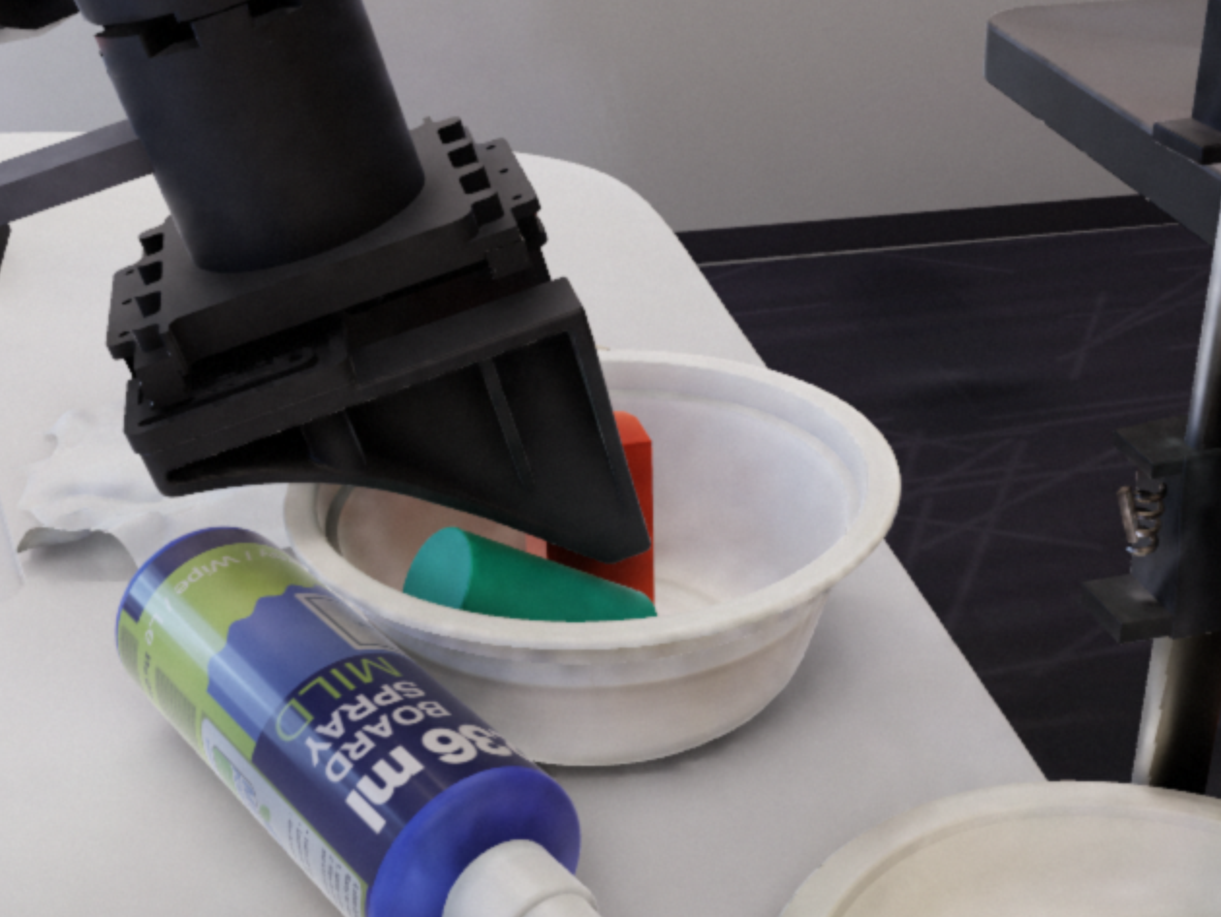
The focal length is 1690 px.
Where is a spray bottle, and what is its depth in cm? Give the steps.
Pixel: (468, 859)
Endpoints: (292, 857), (454, 696)
Size in pixels = √((454 − 292)² + (857 − 696)²) = 228 px
Physical size ≈ 4.8 cm
Depth = focal length × physical size ÷ size in pixels = 1690 × 4.8 ÷ 228 = 35.6 cm
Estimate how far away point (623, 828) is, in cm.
40.1
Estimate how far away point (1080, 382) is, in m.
2.337
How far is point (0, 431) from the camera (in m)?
0.595
